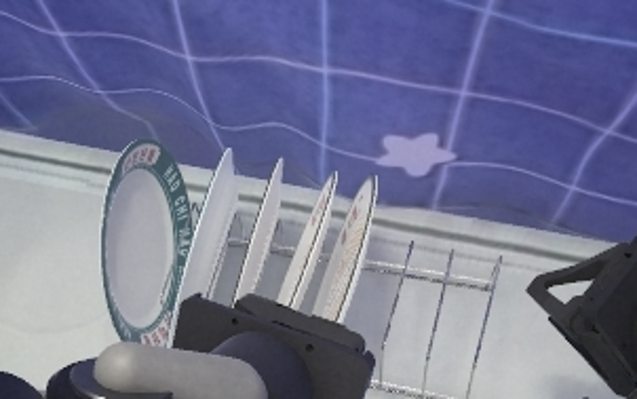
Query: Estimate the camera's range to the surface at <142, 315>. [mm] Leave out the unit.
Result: 705
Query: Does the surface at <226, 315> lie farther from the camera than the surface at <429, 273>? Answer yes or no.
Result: No.
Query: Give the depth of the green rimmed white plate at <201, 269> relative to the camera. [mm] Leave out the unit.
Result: 626
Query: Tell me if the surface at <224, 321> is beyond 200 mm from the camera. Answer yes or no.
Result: Yes.
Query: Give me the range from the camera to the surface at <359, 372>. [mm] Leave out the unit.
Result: 408
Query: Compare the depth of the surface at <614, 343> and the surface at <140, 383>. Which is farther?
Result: surface at <614, 343>
